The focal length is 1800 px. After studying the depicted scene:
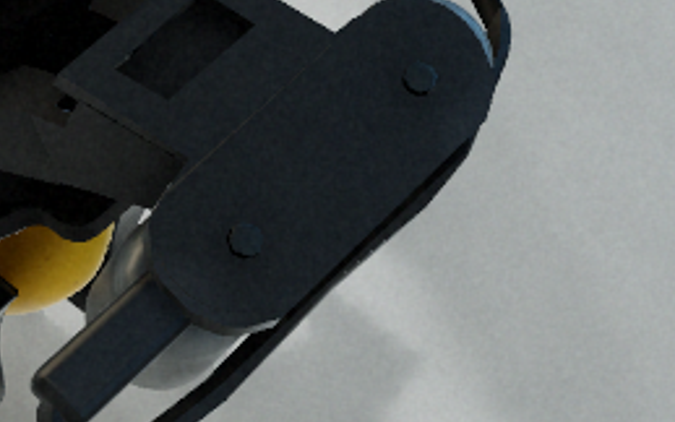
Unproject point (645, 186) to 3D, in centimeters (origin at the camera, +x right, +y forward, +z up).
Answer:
(8.2, 49.0, 0.6)

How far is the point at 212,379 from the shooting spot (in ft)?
0.979

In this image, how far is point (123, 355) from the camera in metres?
0.280

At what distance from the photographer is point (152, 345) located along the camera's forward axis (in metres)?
0.282

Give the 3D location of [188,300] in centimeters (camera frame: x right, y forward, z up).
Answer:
(-2.3, 28.4, -1.4)

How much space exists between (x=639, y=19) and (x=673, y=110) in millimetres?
33

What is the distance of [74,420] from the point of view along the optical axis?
0.275 meters

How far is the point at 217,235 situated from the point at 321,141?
26 mm

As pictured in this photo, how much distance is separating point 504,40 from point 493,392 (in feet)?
0.451

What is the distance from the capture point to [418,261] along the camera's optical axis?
47.2 cm

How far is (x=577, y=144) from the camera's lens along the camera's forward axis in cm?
49.7

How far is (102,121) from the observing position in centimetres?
29.6

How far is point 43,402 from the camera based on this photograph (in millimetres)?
276

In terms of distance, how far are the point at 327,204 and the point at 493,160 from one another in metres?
0.200

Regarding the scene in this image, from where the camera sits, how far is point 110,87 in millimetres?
293

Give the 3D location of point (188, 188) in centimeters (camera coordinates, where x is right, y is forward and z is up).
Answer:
(-2.4, 29.0, 0.4)

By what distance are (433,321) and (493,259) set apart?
2.5 centimetres
